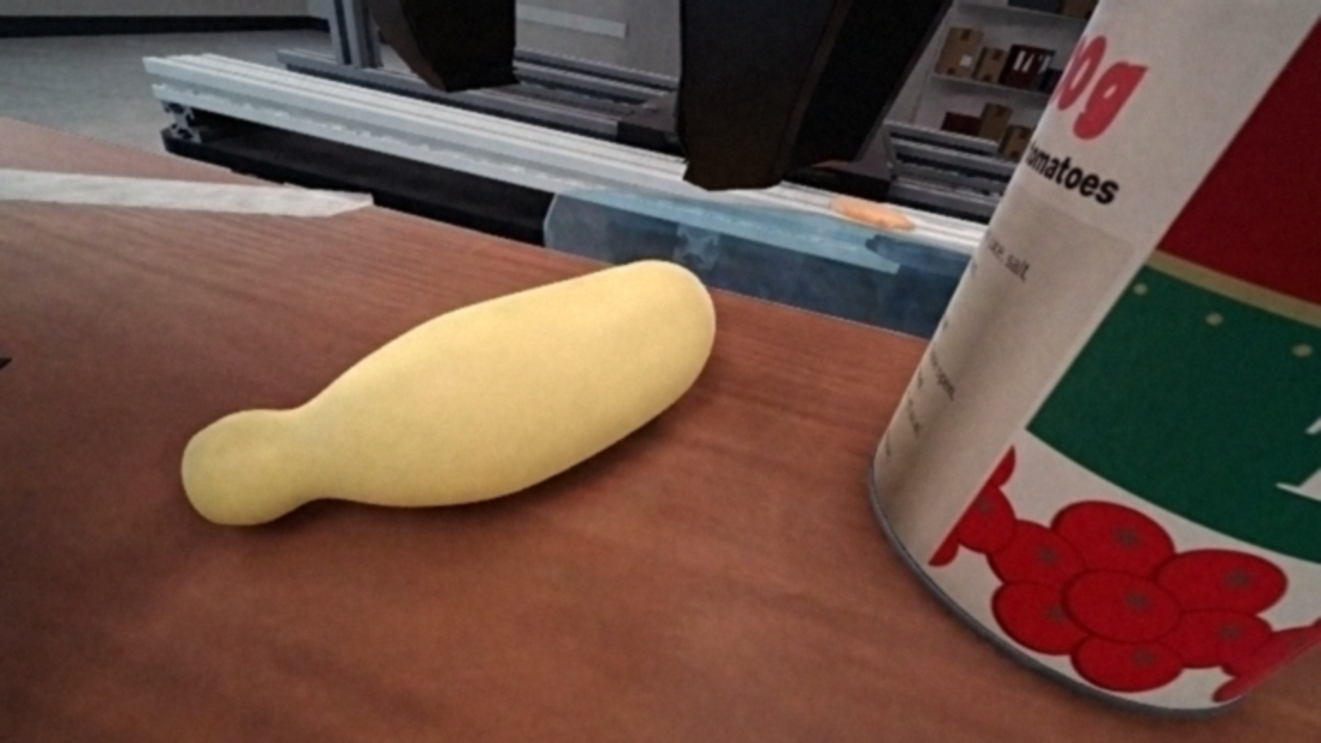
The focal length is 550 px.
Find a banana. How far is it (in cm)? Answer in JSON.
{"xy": [453, 394], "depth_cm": 7.2}
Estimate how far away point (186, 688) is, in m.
0.06
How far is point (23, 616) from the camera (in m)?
0.07
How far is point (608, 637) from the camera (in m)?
0.07
